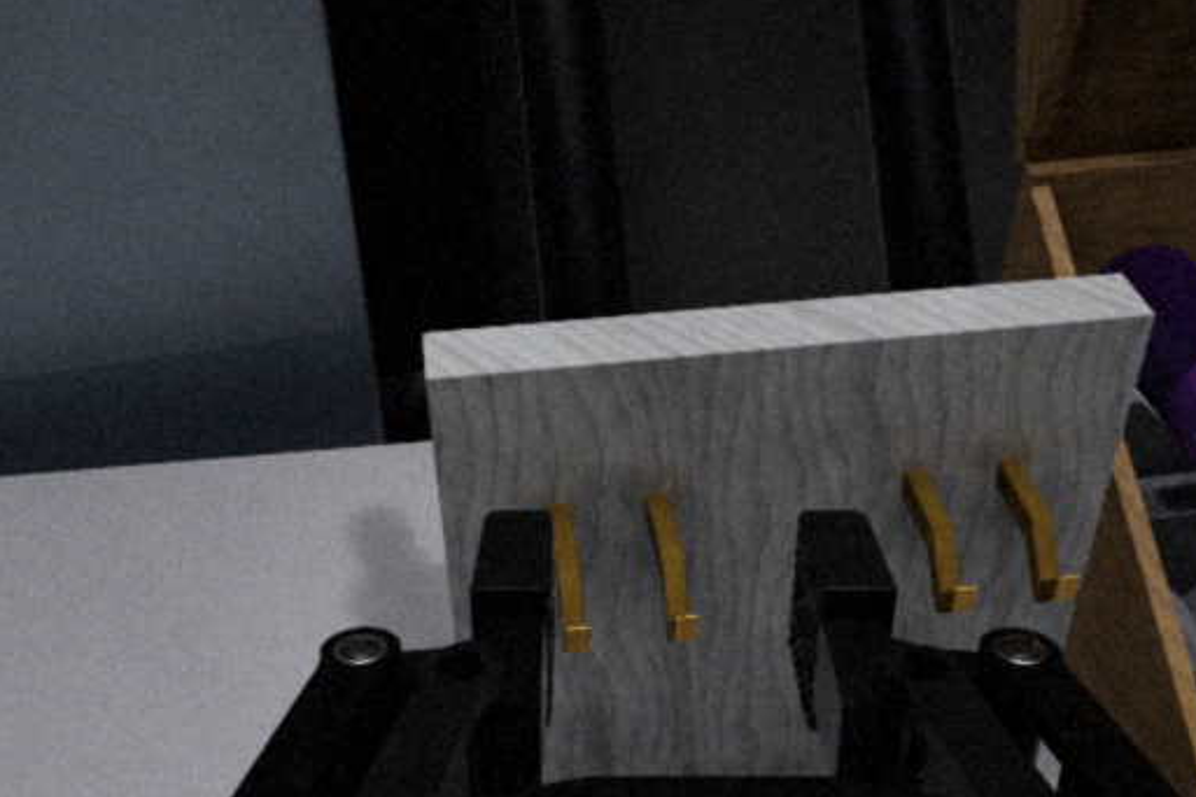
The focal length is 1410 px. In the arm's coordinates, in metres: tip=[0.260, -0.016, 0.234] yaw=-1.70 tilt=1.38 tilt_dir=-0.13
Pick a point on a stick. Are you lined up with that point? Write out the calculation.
Stick: at (922, 159)
Spot straight below the gripper: below the picture
Gap right in the picture: about 0.051 m
Gap up in the picture: about 0.125 m
Picture right, in the arm's axes = (cos(yaw), sin(yaw)) = (cos(-1.70), sin(-1.70)) = (-0.129, -0.992)
Picture up, in the arm's axes = (-sin(yaw), cos(yaw)) = (0.992, -0.129)
Move = gap right * picture right + gap up * picture up = 0.051 * (-0.129, -0.992) + 0.125 * (0.992, -0.129) = (0.117, -0.067) m
Target = tip + move = (0.260, -0.016) + (0.117, -0.067) = (0.377, -0.083) m
Length of the move = sqrt(0.117^2 + (-0.067)^2) = 0.135 m
Lined up (within 0.02 m)? 0.135 >= 0.02, so no
